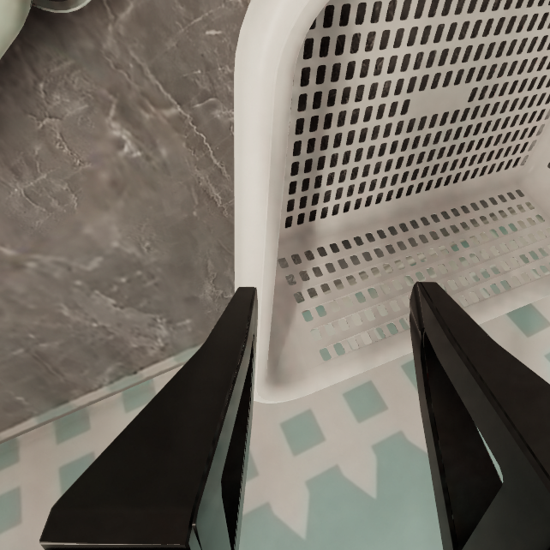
Taking the spot at (421,136) as the reference, how far behind it is the spot at (212,307) in depth? Use cm. -> 6.5 centimetres
Which is further off, the spot at (548,397) or the spot at (96,395)? -> the spot at (96,395)
Estimate depth: the spot at (312,230). Use cm. -> 35.3 centimetres
Estimate the real-world distance between the spot at (96,395) and the spot at (212,307). Use cm. -> 12.4 centimetres
